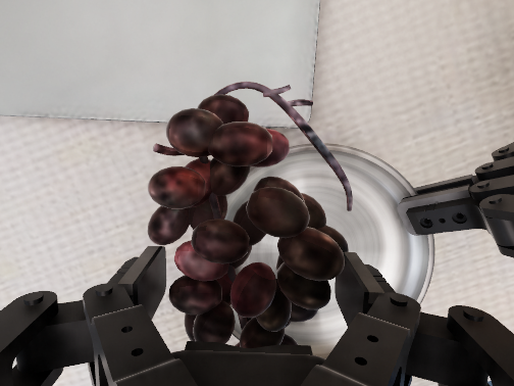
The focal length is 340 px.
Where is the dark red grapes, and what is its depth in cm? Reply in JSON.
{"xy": [197, 128], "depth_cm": 12.2}
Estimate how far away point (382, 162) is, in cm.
19.2
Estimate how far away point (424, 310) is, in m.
0.314
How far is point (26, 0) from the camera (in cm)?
26.1
